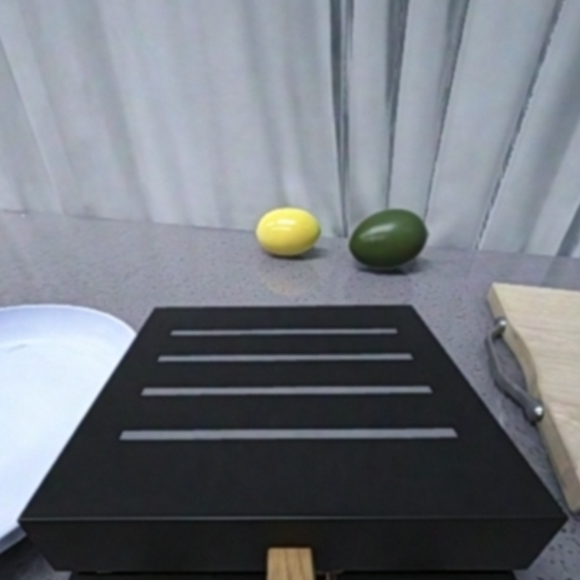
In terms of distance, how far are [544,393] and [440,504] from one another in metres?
0.16

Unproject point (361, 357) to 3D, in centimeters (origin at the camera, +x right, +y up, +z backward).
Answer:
(3.4, -4.0, -16.0)

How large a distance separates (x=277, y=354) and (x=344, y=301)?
200mm

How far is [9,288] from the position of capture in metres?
0.37

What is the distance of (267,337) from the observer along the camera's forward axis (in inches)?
6.93

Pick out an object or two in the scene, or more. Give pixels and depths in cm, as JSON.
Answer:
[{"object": "dark green lime", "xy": [384, 232], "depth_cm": 38.8}, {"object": "yellow lemon", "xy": [295, 224], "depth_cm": 42.9}]

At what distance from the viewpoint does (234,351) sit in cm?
16.3

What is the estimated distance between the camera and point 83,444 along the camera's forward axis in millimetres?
107

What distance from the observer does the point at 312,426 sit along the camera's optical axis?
118 mm

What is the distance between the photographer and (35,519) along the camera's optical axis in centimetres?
8.2

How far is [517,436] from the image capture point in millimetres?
198

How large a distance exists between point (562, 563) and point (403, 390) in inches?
4.21

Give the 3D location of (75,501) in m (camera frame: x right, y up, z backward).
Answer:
(-0.064, -0.067, -0.087)

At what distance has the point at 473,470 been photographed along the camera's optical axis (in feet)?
0.33
